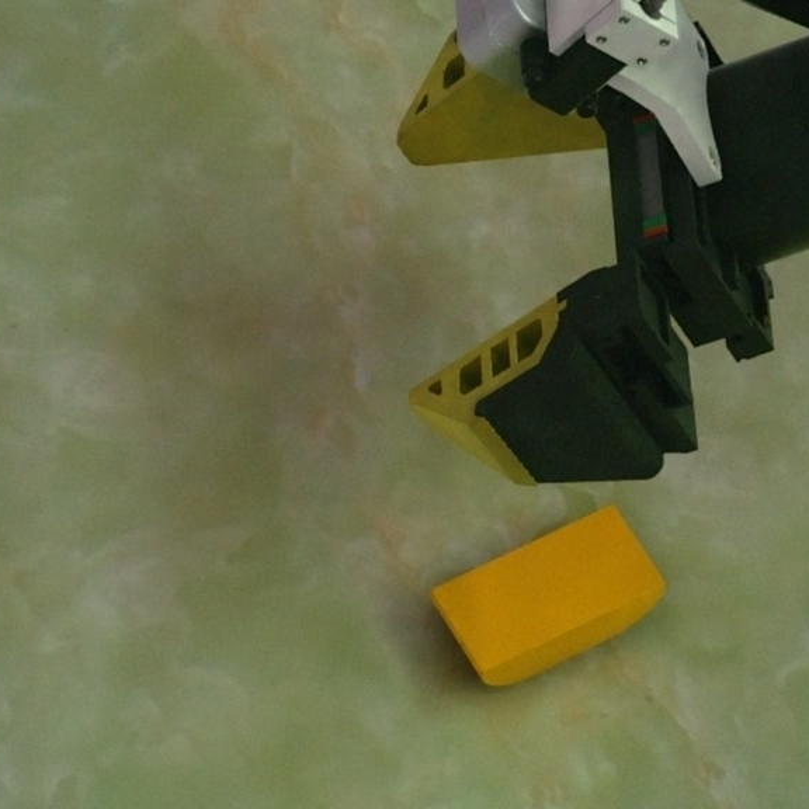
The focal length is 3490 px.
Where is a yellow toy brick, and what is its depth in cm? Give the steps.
Pixel: (533, 634)
Endpoints: (459, 643), (646, 554)
Size in the image = sqrt((646 - 459)**2 + (643 - 554)**2) = 207 px
Physical size ~ 6.4 cm
Distance from the camera = focal length * physical size / size in the image = 3490 * 6.4 / 207 = 107.9 cm
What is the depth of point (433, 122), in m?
1.037
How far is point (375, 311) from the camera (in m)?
1.128
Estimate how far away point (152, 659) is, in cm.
105.9
